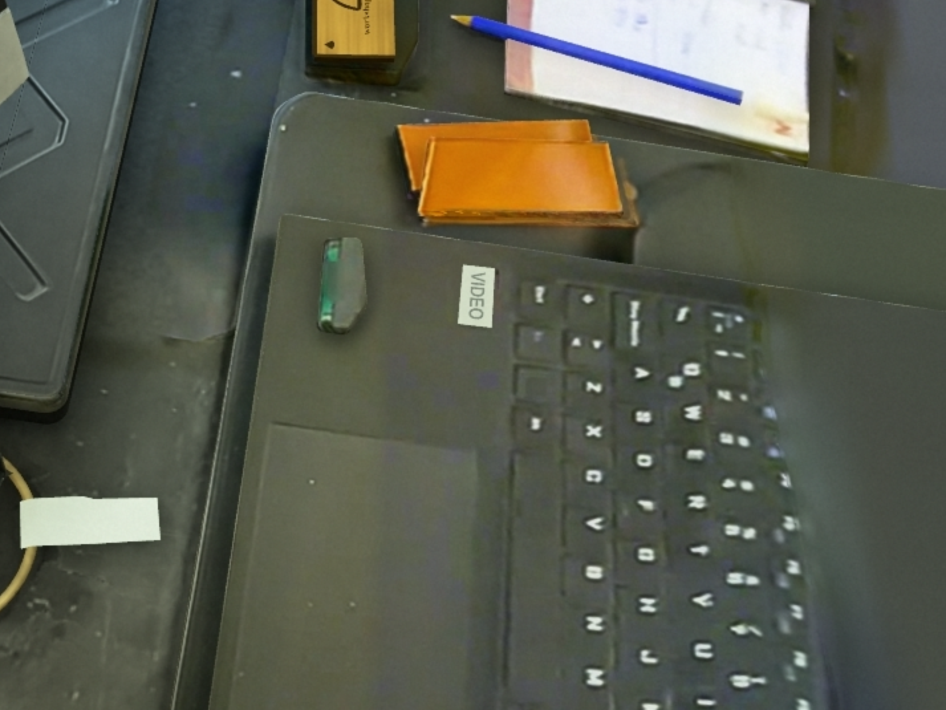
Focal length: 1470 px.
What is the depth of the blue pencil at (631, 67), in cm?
67.0
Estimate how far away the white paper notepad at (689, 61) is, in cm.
68.2
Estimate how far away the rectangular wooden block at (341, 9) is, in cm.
68.1
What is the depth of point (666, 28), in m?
0.687
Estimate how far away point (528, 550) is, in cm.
51.4
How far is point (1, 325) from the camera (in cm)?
55.4
